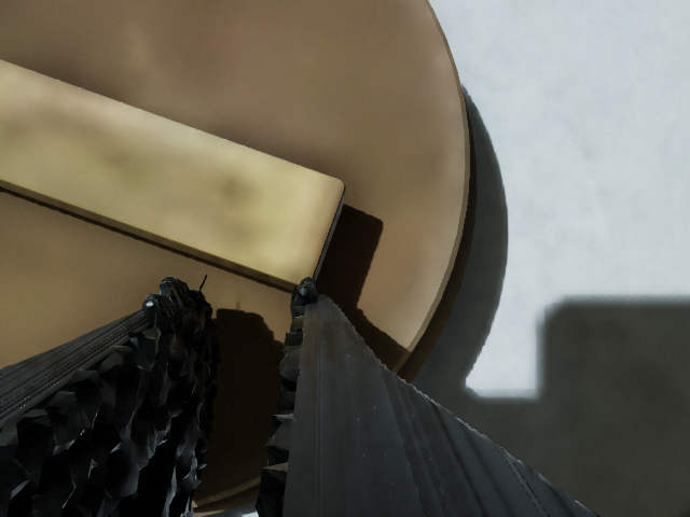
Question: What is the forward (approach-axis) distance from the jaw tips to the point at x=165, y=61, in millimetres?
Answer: 27 mm

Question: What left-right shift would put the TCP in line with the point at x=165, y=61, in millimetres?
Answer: left 15 mm

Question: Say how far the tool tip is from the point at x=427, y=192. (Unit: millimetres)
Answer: 33 mm

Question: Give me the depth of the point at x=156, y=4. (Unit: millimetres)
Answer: 102 mm

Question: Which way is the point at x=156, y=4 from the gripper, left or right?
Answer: left

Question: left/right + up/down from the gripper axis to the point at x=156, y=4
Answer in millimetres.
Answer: left 17 mm, up 38 mm

